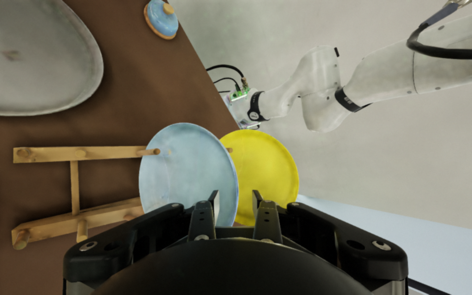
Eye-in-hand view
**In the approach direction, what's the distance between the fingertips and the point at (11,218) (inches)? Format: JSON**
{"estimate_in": 0.9}

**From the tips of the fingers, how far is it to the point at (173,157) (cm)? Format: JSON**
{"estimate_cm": 12.9}

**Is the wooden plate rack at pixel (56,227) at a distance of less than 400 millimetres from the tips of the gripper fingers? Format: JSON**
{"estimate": true}

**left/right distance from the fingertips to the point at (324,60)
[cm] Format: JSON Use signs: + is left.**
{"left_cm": -23.9}

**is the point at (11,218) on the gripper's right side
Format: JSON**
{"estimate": false}

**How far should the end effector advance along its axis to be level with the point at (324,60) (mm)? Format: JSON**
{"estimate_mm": 215}

